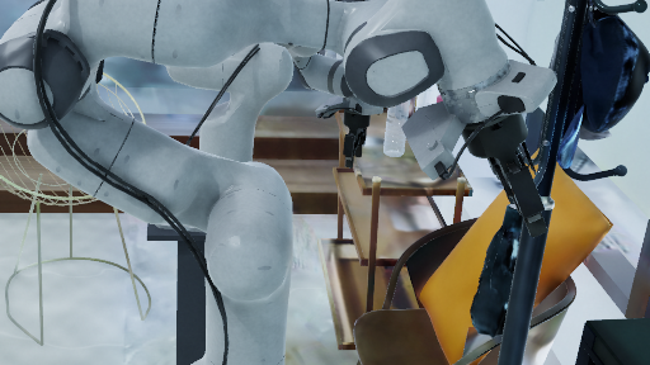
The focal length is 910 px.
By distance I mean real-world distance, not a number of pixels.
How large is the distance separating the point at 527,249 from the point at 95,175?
93.8 cm

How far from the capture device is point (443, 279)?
7.710ft

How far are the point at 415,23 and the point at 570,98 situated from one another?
0.701m

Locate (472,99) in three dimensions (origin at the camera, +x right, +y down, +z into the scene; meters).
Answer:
(0.168, -0.094, 1.037)

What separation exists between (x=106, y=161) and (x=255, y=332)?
298 mm

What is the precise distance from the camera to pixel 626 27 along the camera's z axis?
1520 millimetres

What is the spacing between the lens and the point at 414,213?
9.414 feet

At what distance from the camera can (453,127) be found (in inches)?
41.62

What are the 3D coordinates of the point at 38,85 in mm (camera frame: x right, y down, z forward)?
(-303, -103, 967)

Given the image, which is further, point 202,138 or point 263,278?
point 202,138

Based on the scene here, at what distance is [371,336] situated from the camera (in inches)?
90.91

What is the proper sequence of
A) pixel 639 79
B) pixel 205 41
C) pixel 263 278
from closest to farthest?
pixel 205 41
pixel 263 278
pixel 639 79

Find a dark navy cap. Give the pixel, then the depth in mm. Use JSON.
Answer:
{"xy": [601, 71], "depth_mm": 1521}

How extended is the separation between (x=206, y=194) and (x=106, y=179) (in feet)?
0.498

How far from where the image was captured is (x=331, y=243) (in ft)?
10.593

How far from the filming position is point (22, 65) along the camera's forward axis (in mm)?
968

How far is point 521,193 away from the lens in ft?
3.479

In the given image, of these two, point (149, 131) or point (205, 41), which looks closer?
point (205, 41)
